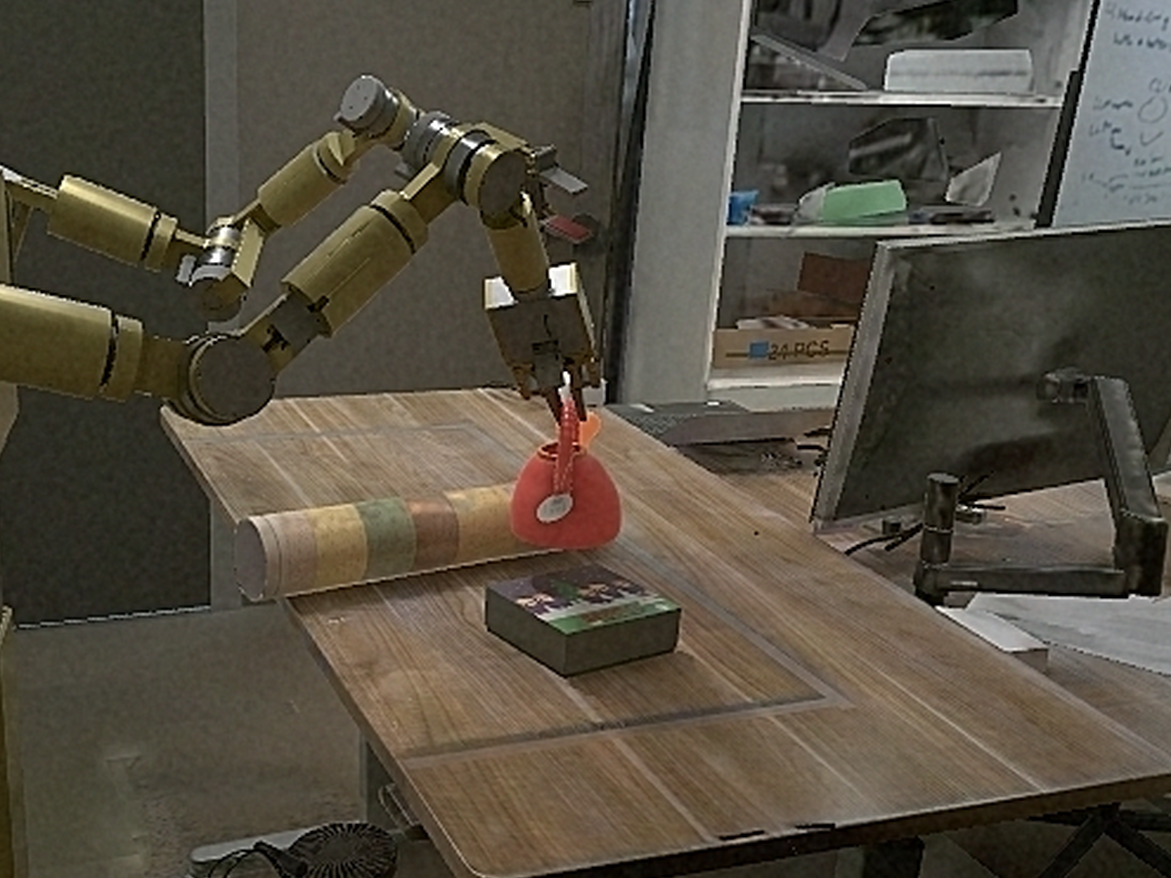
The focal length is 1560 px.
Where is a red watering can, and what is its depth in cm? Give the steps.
Position in the image: (573, 498)
Edges: (566, 399), (566, 549)
Size in the image = 549 - 399 = 150 px
Real size ≈ 16.1 cm
Depth = focal length · real size / size in the image = 1560 · 16.1 / 150 = 167.4 cm
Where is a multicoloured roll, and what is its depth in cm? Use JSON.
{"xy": [360, 552], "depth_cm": 179.6}
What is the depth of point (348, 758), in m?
3.29
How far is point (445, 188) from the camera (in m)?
1.43
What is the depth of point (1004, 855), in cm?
301.3
